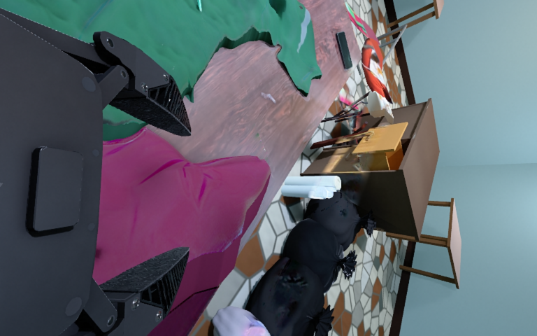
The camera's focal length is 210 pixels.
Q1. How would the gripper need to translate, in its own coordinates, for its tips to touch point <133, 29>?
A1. 0.165 m left, 0.262 m up, 0.103 m forward.

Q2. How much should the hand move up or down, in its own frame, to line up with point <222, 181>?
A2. 0.016 m up.

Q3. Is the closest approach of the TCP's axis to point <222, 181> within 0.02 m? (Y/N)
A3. N.

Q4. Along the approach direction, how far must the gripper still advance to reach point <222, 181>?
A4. 0.232 m.

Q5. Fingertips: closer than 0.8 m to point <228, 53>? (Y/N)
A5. Y.

